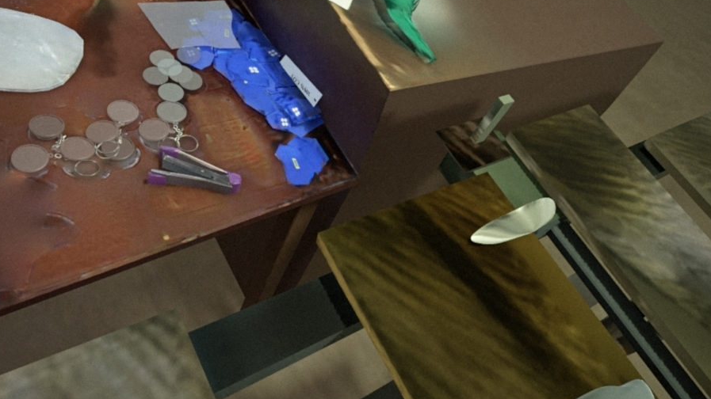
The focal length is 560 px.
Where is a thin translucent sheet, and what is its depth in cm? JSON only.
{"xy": [210, 27], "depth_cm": 94.6}
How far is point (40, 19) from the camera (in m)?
0.842
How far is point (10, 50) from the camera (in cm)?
79.2
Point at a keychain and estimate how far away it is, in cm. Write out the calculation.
Pixel: (118, 111)
Edges: (107, 113), (138, 113)
Apparent span = 138 - 107 = 31 px
True span ≈ 4.1 cm
Depth = focal length · true span / apparent span = 560 · 4.1 / 31 = 74.1 cm
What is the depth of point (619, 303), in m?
0.596
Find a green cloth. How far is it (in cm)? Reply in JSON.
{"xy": [398, 3], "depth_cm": 80.9}
